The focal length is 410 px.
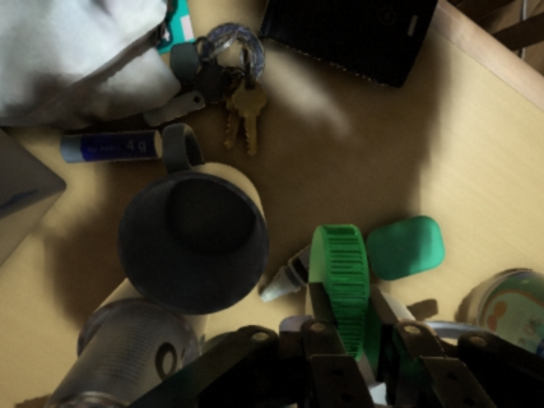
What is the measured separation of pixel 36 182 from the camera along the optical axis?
28.4 cm

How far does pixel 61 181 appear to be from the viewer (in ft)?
1.025

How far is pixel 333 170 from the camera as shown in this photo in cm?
31.9

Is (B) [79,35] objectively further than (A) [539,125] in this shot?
No

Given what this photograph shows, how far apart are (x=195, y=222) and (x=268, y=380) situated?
0.216 m

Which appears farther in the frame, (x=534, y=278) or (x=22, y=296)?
(x=22, y=296)

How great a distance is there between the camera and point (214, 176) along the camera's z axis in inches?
9.10

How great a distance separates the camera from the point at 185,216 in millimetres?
321

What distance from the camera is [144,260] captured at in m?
0.264

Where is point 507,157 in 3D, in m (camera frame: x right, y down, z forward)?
(0.189, -0.037, 0.318)

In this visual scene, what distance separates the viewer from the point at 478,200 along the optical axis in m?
0.326

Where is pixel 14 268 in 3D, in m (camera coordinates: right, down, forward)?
(-0.207, 0.052, 0.335)

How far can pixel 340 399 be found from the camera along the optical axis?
0.085m

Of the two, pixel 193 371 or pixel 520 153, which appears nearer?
pixel 193 371

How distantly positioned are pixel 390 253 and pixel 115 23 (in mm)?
240

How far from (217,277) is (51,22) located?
0.585 feet

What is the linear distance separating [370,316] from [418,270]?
0.187 meters
